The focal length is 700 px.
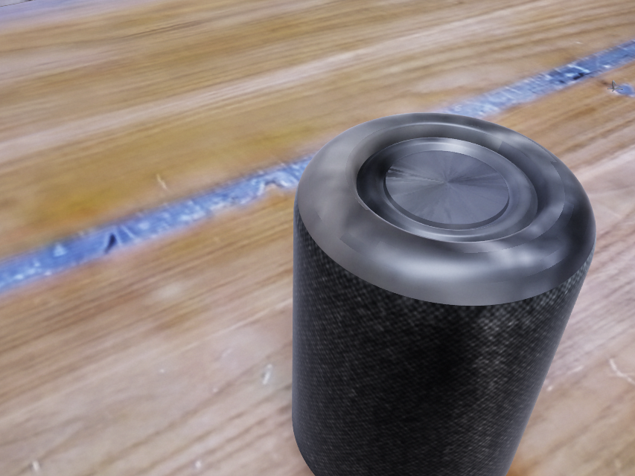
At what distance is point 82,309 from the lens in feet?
0.918

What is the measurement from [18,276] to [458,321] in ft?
0.686

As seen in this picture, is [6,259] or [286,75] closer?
[6,259]

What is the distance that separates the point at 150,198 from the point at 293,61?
15.8 centimetres

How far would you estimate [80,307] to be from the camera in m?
0.281

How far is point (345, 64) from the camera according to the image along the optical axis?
17.43 inches

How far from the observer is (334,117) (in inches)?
15.55

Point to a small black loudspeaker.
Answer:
[391, 357]

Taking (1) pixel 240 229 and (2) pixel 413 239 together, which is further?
(1) pixel 240 229

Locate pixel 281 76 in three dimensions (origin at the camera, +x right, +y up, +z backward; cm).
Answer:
(-2.2, 9.9, -42.8)

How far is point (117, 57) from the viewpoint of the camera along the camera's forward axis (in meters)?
0.440

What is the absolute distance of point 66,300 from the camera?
28.3 centimetres

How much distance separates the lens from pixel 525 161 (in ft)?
0.608

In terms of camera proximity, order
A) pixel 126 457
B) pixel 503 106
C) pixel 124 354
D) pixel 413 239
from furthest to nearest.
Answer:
pixel 503 106
pixel 124 354
pixel 126 457
pixel 413 239

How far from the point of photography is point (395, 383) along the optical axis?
17.3 cm

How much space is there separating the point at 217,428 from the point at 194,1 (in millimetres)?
362

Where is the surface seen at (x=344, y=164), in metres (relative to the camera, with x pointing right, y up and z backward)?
(0.007, 0.019, -0.179)
